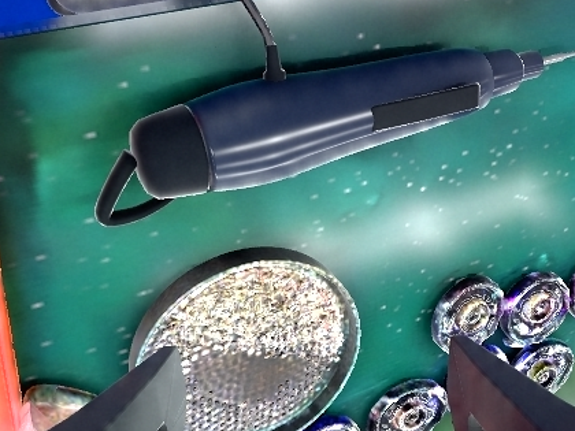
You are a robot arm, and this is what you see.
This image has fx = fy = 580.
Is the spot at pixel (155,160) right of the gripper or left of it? left
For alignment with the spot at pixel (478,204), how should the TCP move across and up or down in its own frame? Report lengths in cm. right by 9.9 / down by 6.4
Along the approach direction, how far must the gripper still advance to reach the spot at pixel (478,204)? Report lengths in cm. 21.2
